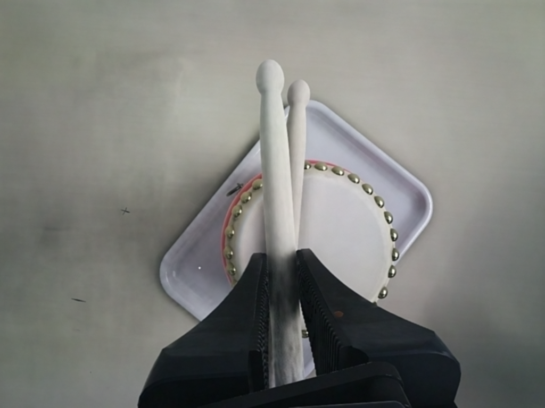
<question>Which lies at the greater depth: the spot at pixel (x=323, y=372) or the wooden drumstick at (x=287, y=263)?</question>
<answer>wooden drumstick at (x=287, y=263)</answer>
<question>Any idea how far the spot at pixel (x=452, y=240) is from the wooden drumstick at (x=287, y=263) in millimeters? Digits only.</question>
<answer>255</answer>
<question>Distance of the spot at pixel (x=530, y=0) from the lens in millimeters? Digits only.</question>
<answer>289</answer>
